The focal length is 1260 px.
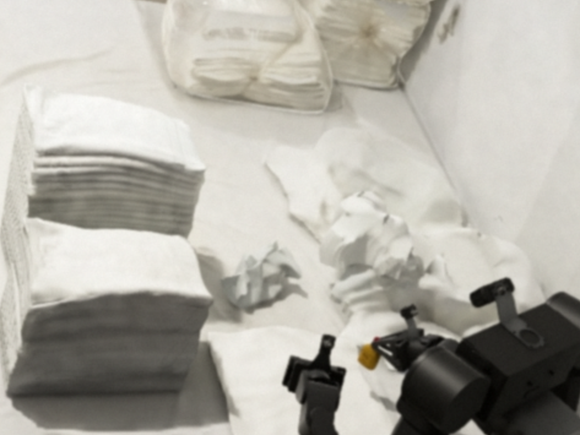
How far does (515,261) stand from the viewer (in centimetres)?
316.8

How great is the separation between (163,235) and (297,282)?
1.801ft

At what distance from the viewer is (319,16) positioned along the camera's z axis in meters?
3.96

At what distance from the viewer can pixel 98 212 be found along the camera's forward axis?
270.6 cm

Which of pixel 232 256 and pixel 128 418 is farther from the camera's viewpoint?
pixel 232 256

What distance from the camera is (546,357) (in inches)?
89.93

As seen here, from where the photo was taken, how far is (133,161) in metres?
2.68

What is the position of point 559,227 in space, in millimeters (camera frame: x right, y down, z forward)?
(683, 25, 3180)

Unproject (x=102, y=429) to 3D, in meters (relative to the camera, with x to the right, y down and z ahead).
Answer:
(-0.378, 0.427, 2.546)

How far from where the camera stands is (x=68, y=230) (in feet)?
8.44

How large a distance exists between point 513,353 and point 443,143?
1.71 m

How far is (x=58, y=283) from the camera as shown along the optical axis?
2444 mm

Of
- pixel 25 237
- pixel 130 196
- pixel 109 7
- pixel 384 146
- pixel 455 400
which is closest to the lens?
pixel 455 400

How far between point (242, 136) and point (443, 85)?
2.364ft

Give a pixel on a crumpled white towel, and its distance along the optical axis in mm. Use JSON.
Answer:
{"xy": [379, 245], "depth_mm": 3061}

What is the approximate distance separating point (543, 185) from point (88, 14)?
1.59 metres

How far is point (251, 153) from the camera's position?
358.2cm

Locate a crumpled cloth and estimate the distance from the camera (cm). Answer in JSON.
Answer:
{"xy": [263, 266], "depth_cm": 302.5}

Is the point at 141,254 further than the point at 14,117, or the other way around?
the point at 14,117
